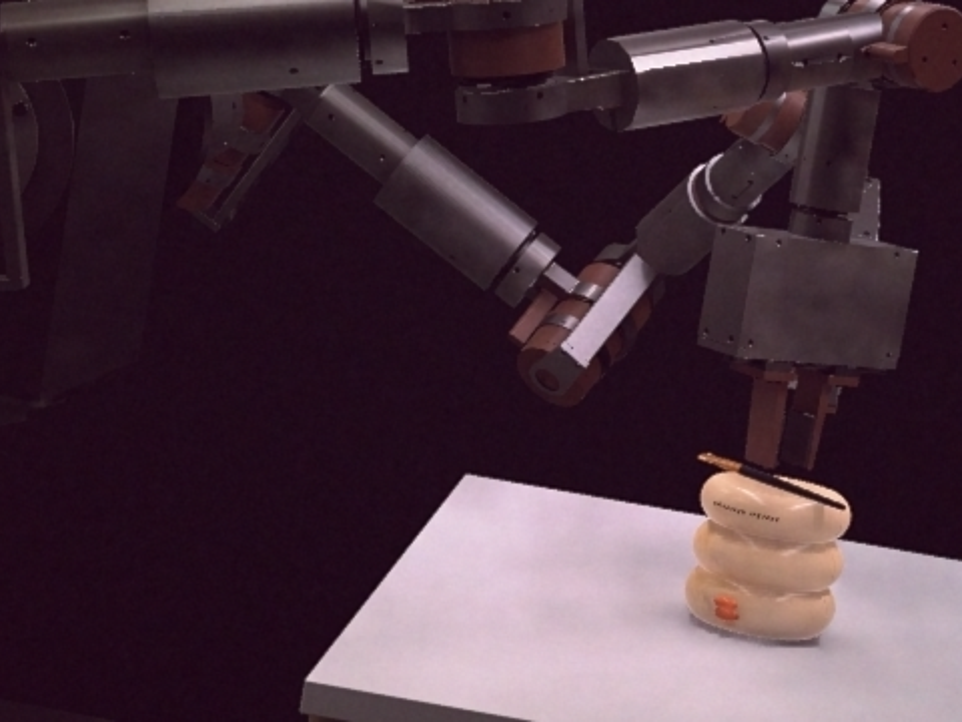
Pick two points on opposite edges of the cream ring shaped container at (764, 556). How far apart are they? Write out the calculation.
True span: about 10.3 cm
Edges: (691, 542), (841, 570)
Span in the image = sqrt((841 - 691)^2 + (570 - 542)^2) = 153 px
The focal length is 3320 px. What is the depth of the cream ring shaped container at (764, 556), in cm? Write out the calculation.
Distance from the camera = focal length * true span / span in the image = 3320 * 10.3 / 153 = 223.5 cm
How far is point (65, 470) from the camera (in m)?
3.581
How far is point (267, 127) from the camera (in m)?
2.829
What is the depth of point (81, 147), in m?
2.292
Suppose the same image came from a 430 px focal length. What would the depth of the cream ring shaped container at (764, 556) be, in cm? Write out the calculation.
Distance from the camera = focal length * true span / span in the image = 430 * 10.3 / 153 = 28.9 cm
